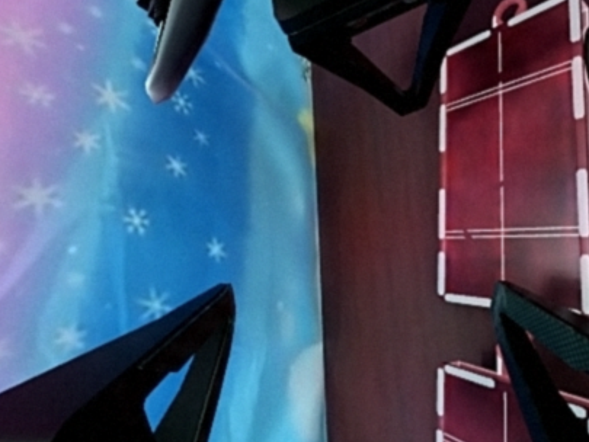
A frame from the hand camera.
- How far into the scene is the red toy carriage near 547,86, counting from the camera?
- Its depth is about 150 mm.
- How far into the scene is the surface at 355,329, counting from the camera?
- Its depth is about 316 mm.
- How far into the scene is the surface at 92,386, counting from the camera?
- Its depth is about 73 mm.
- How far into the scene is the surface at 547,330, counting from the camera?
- Its depth is about 88 mm.
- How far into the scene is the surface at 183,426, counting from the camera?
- Its depth is about 110 mm.
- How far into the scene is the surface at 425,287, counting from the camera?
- Its depth is about 254 mm.
